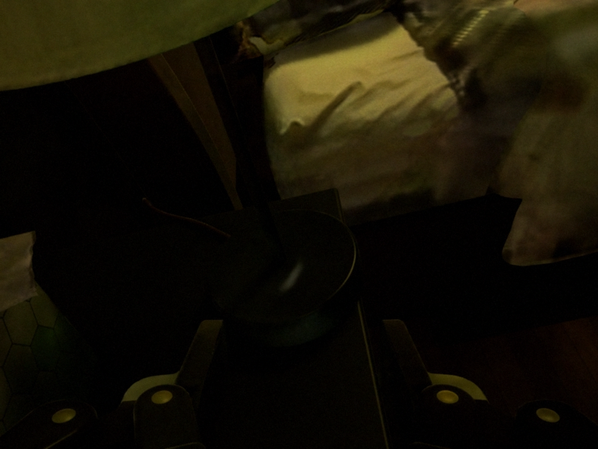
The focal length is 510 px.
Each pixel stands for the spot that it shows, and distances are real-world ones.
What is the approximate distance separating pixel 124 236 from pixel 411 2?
63.1 cm

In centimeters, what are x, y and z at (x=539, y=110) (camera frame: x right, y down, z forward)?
(30.3, -14.4, 64.3)

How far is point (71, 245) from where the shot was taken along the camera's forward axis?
919 mm

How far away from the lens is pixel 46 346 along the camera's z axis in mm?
335

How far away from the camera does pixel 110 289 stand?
0.45 metres

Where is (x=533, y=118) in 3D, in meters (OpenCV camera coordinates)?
(0.298, -0.135, 0.650)

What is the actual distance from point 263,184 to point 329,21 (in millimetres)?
912

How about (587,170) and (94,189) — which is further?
(94,189)

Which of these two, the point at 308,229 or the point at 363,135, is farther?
the point at 363,135

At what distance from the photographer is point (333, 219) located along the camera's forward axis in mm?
407

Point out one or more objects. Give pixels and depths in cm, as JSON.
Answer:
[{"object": "table lamp", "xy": [313, 260], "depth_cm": 37.9}, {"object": "lamp cord", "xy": [200, 224], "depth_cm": 48.1}]

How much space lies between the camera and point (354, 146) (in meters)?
0.67

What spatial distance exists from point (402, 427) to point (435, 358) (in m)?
1.01

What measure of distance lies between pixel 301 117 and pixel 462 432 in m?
0.60

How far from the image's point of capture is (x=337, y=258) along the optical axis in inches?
14.76

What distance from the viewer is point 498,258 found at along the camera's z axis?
0.78m

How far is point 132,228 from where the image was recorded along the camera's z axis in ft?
3.94

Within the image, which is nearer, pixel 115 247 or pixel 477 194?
pixel 115 247
